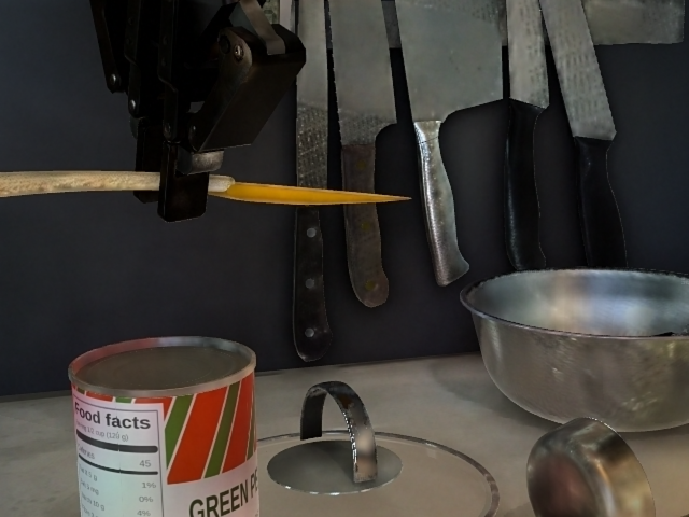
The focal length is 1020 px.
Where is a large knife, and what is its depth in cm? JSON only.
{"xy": [366, 96], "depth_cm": 73.6}
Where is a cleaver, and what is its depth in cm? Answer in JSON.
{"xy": [458, 55], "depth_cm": 74.9}
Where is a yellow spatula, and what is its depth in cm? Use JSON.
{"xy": [12, 184], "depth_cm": 40.4}
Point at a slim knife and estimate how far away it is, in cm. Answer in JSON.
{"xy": [593, 112], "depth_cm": 78.8}
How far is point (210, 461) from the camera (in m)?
0.393
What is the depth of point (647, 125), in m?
0.819
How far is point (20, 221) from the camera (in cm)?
70.8
